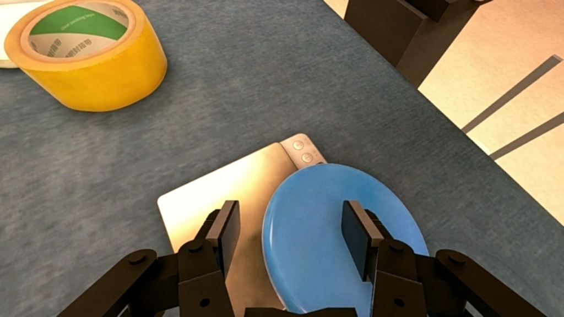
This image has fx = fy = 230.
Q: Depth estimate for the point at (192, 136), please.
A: 20.4 cm
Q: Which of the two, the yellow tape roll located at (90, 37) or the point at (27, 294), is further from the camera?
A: the yellow tape roll located at (90, 37)
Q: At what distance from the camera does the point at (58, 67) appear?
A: 17.3 cm
